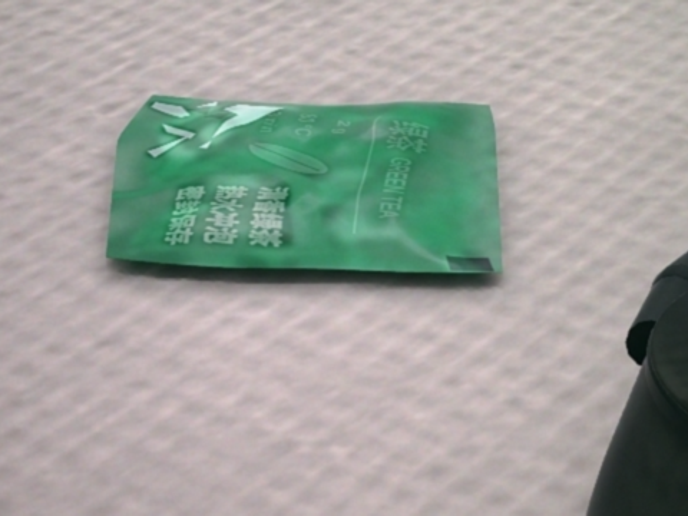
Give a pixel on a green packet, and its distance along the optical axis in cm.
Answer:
(320, 201), 72.0 cm

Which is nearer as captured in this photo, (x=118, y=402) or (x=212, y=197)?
(x=118, y=402)

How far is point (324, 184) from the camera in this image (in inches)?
28.68

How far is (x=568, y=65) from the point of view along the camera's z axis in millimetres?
815

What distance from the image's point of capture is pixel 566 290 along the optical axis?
0.71 meters

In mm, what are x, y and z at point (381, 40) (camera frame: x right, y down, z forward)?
(10, -60, 824)

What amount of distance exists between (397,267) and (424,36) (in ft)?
0.46

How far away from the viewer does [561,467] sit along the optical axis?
64.0 cm

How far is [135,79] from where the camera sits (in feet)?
2.61

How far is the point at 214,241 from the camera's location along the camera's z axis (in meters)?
0.70

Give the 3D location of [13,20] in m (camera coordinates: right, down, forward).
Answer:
(-0.091, -0.065, 0.824)

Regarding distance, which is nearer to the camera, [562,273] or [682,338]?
[682,338]

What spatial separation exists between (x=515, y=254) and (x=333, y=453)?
0.10 meters

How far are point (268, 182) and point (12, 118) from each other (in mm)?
83

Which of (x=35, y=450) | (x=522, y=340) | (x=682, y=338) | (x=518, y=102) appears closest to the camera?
(x=682, y=338)

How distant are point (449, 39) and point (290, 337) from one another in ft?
0.56

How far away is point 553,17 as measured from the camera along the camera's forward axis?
842 mm

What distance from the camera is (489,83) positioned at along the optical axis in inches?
31.61
